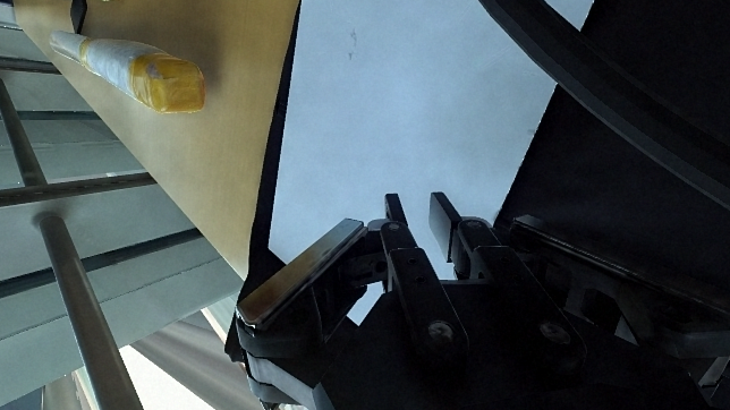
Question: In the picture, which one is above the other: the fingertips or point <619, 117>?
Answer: Point <619, 117>

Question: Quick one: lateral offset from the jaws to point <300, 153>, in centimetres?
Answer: left: 8.4

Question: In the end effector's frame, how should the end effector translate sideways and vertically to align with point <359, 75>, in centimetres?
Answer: left: 3.0, up: 7.1

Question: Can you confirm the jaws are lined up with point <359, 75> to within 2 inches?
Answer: No

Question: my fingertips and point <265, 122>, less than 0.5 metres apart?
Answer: Yes

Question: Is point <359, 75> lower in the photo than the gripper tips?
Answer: No

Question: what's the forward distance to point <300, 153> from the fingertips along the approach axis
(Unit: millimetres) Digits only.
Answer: 114

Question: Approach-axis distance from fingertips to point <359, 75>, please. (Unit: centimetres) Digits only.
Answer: 8.1

